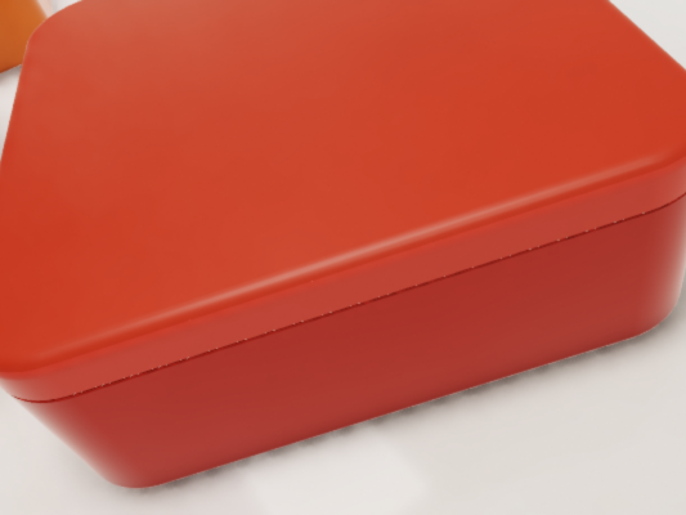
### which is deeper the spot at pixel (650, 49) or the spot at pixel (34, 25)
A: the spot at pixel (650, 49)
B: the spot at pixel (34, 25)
B

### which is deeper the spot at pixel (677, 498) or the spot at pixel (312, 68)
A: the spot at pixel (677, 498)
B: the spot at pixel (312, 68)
B

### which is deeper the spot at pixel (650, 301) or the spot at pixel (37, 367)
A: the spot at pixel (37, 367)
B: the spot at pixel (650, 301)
B

